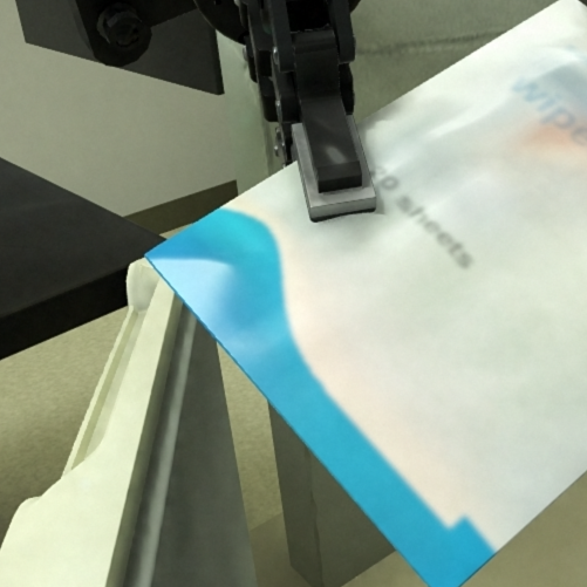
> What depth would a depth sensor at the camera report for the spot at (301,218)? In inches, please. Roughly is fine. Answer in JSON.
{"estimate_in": 10}
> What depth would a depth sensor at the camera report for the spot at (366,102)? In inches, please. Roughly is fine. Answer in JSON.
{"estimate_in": 40}
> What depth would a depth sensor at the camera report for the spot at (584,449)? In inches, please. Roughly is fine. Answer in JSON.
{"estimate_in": 9}
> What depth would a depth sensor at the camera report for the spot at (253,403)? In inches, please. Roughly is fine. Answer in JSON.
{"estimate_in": 71}
